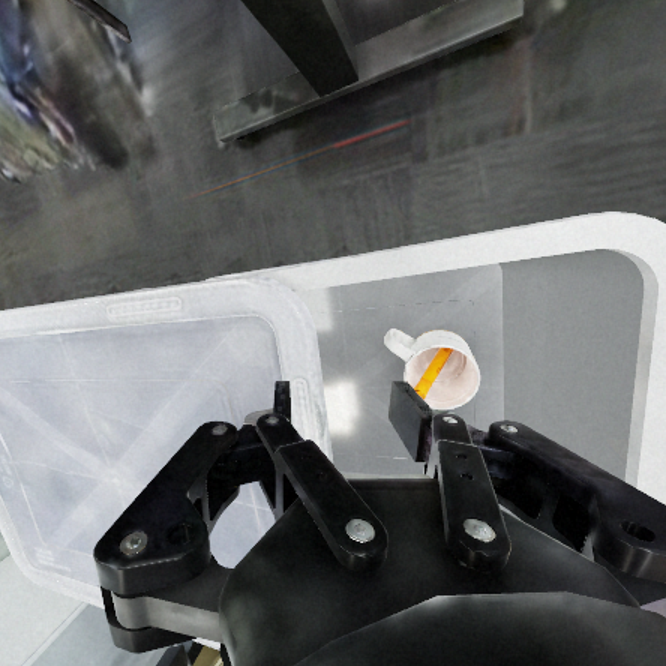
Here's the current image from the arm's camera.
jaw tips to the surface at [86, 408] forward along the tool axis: 19.5 centimeters
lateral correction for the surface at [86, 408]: left
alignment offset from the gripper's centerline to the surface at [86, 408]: left 25.7 centimeters, then down 10.8 centimeters
